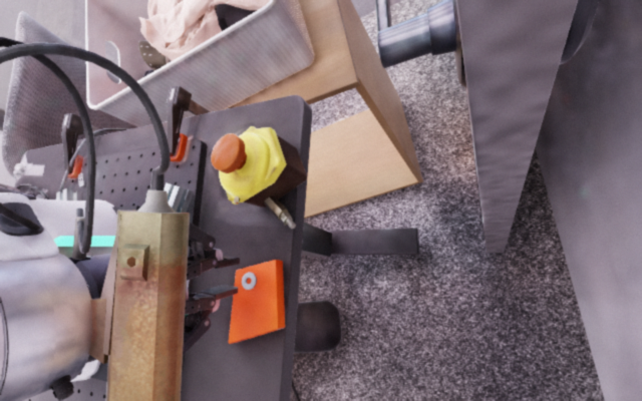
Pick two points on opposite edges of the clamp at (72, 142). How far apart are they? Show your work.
True size ≈ 10.5 cm
Endpoints: (71, 178), (73, 113)
Size in pixels = √((73 − 71)² + (178 − 113)²) = 65 px
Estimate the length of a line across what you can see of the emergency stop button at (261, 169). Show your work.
True size ≈ 10.8 cm
Endpoints: (212, 149), (298, 185)
Size in pixels = √((298 − 212)² + (185 − 149)²) = 93 px
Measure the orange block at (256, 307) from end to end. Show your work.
True size ≈ 7.6 cm
Endpoints: (256, 264), (256, 335)
Size in pixels = 335 − 264 = 71 px
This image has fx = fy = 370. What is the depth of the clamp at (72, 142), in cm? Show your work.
Depth = focal length × true size ÷ size in pixels = 370 × 10.5 ÷ 65 = 59.8 cm
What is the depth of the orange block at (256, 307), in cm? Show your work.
Depth = focal length × true size ÷ size in pixels = 370 × 7.6 ÷ 71 = 39.6 cm
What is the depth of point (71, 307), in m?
0.217
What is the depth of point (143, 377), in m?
0.207
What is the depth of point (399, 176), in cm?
120.6
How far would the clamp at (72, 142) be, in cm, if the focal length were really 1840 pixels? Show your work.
Depth = focal length × true size ÷ size in pixels = 1840 × 10.5 ÷ 65 = 297.2 cm
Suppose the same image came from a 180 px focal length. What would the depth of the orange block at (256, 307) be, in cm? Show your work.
Depth = focal length × true size ÷ size in pixels = 180 × 7.6 ÷ 71 = 19.3 cm
